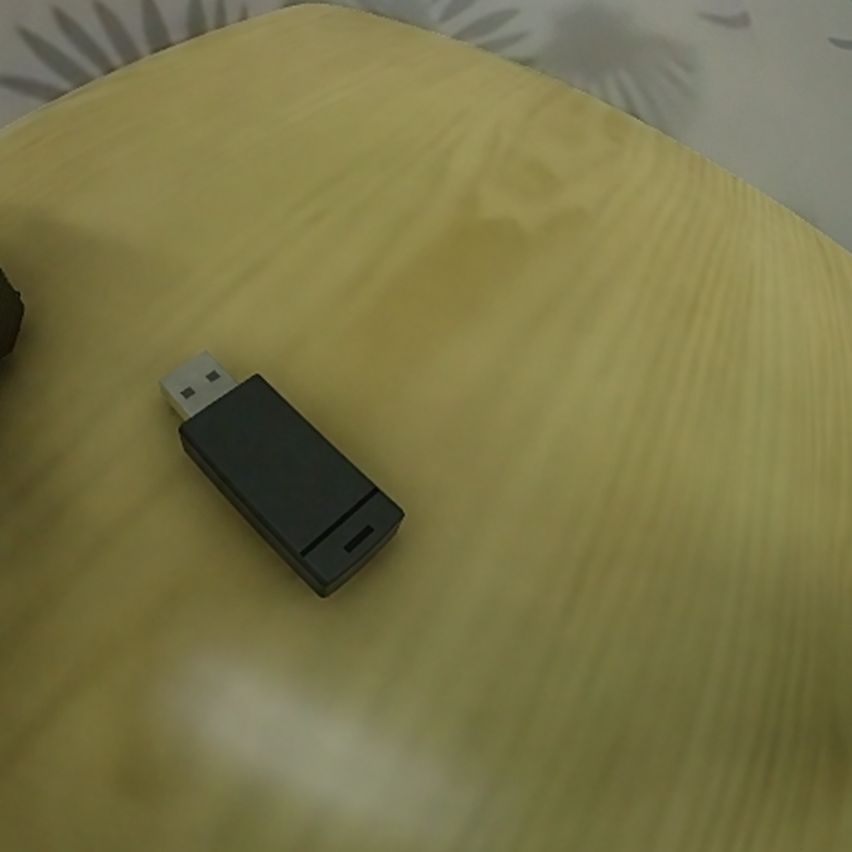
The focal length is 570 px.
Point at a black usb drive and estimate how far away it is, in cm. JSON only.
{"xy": [241, 460], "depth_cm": 9.4}
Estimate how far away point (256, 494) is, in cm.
9.1
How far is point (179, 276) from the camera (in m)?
0.129
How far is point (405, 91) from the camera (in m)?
0.210
